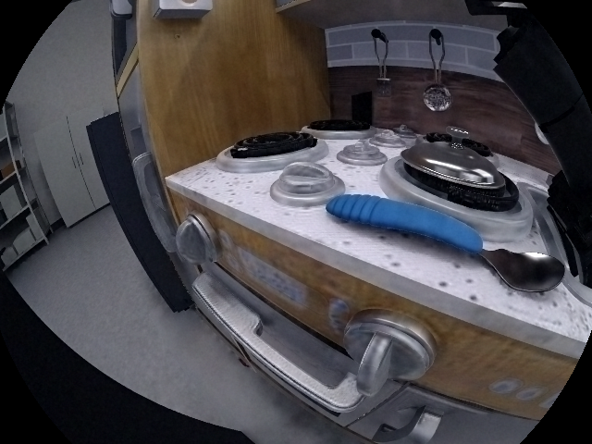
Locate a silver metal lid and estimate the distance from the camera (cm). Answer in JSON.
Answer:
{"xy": [429, 154], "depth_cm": 12.1}

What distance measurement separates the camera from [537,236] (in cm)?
7.9

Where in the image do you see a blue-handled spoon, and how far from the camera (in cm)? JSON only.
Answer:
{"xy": [521, 275], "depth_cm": 6.0}

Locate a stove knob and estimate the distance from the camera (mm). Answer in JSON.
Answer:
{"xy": [309, 177], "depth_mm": 142}

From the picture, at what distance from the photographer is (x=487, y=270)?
0.230ft

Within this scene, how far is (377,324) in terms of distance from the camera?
0.304ft

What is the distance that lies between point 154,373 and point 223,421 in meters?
0.307

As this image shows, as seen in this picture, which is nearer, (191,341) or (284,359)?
(284,359)

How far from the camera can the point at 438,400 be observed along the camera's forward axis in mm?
98

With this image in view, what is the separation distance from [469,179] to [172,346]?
902 millimetres

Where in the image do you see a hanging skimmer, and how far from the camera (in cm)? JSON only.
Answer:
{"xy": [447, 101], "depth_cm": 24.7}

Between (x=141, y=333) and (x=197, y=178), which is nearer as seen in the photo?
(x=197, y=178)

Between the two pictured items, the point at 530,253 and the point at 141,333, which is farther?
the point at 141,333

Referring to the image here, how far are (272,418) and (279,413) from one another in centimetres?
2.6

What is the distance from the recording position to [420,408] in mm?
115

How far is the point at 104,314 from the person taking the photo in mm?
700

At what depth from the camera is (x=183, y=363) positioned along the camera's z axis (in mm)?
562

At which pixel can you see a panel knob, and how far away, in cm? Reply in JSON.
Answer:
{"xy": [189, 241], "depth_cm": 18.9}

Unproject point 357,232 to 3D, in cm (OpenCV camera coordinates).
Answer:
(3.1, 0.5, 10.5)

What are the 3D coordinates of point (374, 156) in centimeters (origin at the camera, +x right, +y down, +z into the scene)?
(7.5, -6.3, 19.3)

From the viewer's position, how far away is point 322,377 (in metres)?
0.253

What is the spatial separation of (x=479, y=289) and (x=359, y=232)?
6.4 centimetres
